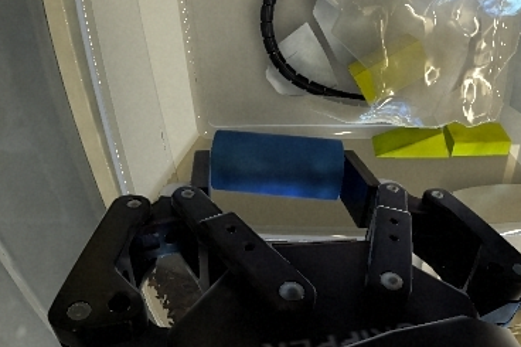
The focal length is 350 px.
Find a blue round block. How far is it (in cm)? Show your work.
Pixel: (296, 176)
Endpoints: (211, 159), (343, 170)
Size in pixels = sqrt((343 - 211)**2 + (170 - 159)**2) = 132 px
True size ~ 5.8 cm
Depth = focal length * true size / size in pixels = 350 * 5.8 / 132 = 15.4 cm
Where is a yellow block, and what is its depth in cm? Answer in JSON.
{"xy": [422, 142], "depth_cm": 24.9}
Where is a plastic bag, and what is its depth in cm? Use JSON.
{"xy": [418, 51], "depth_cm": 21.0}
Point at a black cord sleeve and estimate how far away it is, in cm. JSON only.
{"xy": [316, 87], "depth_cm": 27.0}
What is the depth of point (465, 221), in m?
0.10
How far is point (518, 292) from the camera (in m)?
0.08
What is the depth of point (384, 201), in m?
0.12
